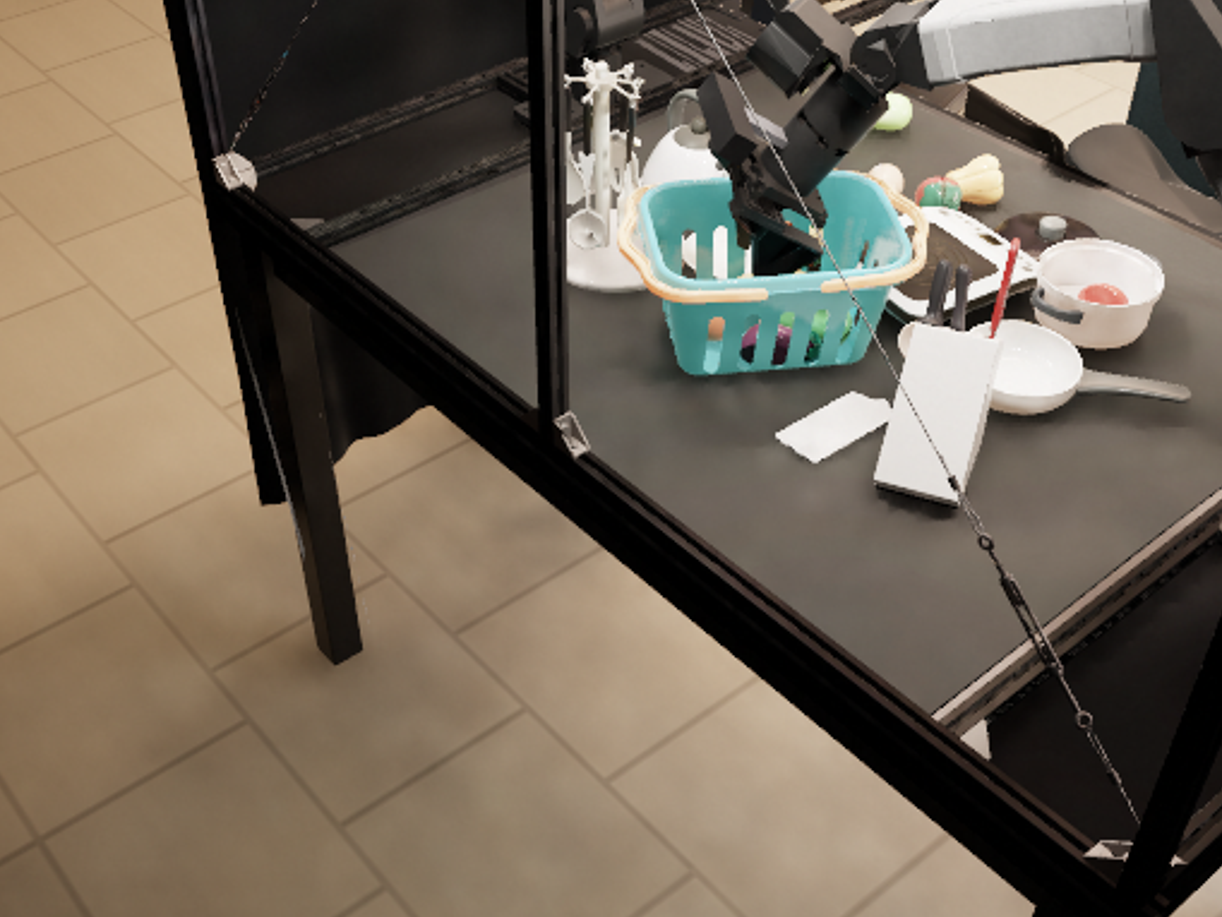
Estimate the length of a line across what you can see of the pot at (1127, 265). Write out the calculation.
True size ≈ 10.6 cm
Edges: (1037, 279), (1152, 308)
Size in pixels = √((1152 - 1037)² + (308 - 279)²) = 119 px
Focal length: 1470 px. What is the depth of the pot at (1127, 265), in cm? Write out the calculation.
Depth = focal length × true size / size in pixels = 1470 × 10.6 / 119 = 130.9 cm
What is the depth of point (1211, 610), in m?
1.15
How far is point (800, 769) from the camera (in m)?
1.98
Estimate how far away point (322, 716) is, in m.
2.06
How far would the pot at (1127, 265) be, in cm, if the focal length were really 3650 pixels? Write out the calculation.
Depth = focal length × true size / size in pixels = 3650 × 10.6 / 119 = 325.1 cm
